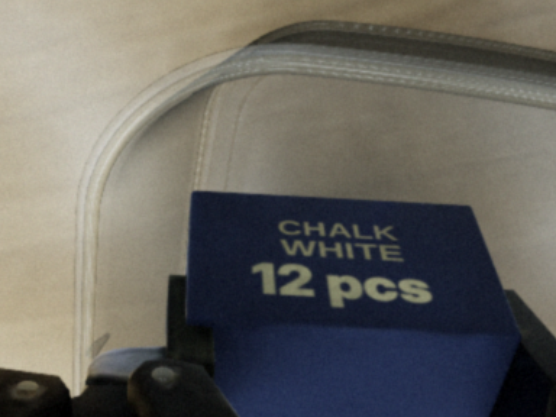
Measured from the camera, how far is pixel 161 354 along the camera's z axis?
0.14 meters

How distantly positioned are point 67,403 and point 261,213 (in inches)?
2.54

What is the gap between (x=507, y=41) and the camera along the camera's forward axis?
0.644 ft

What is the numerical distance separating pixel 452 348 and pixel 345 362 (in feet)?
0.06

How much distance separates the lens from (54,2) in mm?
203

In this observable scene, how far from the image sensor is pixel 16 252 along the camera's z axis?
245 mm

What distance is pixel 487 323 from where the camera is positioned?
0.482 feet

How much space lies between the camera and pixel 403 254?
160 mm

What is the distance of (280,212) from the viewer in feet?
0.55

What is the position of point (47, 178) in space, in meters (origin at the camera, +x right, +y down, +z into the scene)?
(-0.061, -0.008, 0.230)

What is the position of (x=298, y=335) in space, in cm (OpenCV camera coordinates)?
(0.3, 2.0, 14.3)

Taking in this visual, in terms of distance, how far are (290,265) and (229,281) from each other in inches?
0.46

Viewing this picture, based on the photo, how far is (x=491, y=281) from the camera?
0.512 ft

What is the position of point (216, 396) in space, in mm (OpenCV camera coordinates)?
(-8, 25, 114)

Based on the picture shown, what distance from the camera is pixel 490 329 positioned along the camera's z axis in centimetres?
14.6
